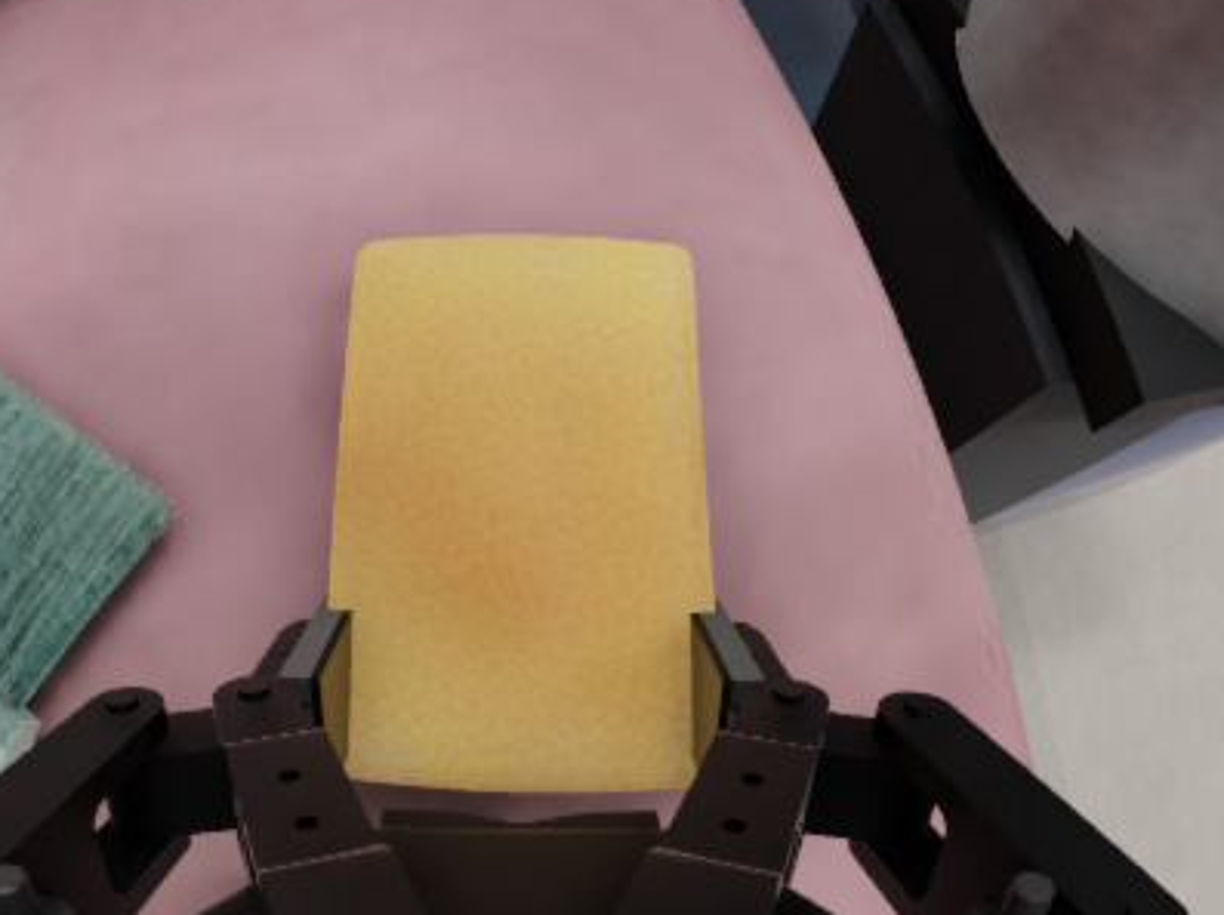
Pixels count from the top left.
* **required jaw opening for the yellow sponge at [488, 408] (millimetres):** 68
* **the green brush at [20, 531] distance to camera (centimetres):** 17.3
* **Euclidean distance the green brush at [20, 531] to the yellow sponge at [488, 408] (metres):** 0.113
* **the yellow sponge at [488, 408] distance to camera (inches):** 6.1
